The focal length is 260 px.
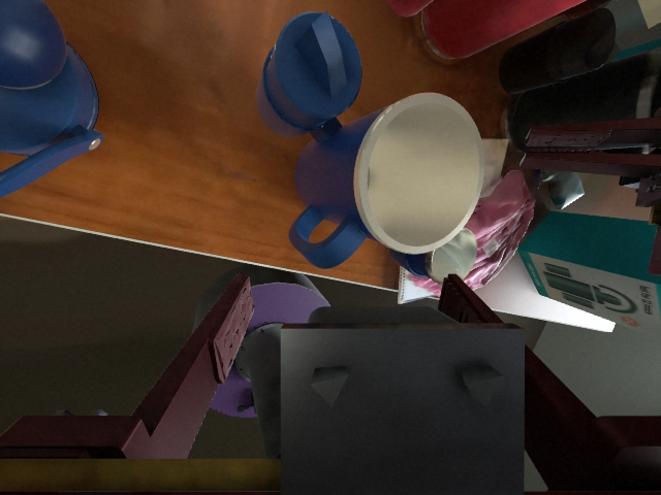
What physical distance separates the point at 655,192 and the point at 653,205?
0.050 ft

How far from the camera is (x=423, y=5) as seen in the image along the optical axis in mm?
330

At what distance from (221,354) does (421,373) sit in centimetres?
8.4

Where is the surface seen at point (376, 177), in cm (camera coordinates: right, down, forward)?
(6.8, -10.3, 39.1)

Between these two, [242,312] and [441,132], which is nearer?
[242,312]

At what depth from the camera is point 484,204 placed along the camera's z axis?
500 millimetres

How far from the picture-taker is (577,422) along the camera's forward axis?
0.063 metres

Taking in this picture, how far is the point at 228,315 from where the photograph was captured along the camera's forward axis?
0.101 metres

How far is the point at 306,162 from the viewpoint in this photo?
31.8 centimetres

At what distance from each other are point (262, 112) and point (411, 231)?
0.201 metres

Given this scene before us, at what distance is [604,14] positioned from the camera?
0.333 meters

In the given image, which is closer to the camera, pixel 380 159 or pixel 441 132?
pixel 441 132

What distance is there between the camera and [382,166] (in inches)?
14.52

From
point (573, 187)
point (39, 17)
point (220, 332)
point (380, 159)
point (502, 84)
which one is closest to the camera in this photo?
point (220, 332)

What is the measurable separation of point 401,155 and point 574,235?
0.477m

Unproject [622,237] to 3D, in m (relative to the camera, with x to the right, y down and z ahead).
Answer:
(0.533, -0.018, 0.483)

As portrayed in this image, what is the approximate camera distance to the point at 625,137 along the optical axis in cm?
18.1
